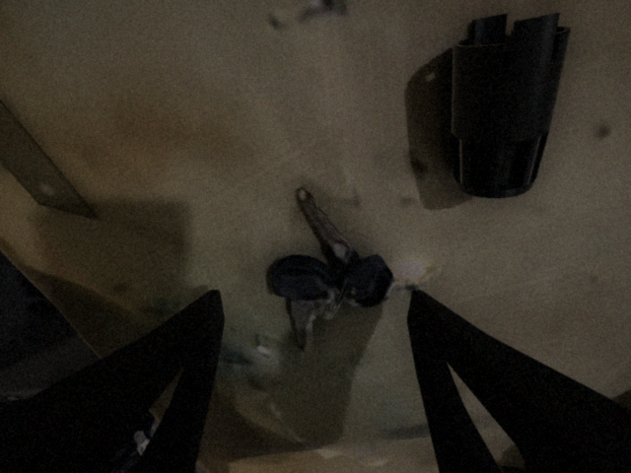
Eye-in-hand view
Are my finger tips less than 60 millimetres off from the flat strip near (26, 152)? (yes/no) No
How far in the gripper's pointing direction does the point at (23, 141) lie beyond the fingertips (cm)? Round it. 2
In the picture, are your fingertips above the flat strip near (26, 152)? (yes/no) No
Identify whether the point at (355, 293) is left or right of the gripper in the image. right
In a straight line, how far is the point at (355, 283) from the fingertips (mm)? 16
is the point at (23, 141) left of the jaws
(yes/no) Yes
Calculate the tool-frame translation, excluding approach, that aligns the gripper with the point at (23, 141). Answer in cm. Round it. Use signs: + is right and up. [-9, 5]
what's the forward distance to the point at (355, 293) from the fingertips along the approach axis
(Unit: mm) 7
